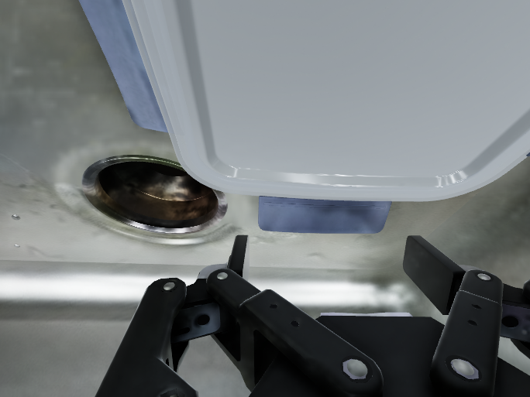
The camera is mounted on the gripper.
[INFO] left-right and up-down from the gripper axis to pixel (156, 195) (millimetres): 124 left and 6 up
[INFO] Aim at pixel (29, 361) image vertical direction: down
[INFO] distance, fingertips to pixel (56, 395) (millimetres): 246
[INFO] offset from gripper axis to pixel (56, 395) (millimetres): 199 left and 143 down
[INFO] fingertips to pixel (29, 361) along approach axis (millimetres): 35
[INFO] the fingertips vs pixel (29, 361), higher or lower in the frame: higher
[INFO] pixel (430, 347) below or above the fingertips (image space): below
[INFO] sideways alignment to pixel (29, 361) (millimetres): 231 left
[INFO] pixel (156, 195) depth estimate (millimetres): 230
